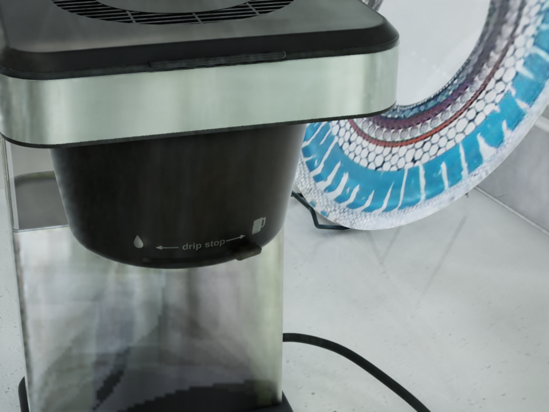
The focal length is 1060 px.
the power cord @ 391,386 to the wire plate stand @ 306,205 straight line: 325 millimeters
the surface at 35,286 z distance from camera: 623 millimeters
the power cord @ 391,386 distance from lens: 736 millimeters
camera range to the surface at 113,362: 659 millimeters
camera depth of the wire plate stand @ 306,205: 1031 millimeters
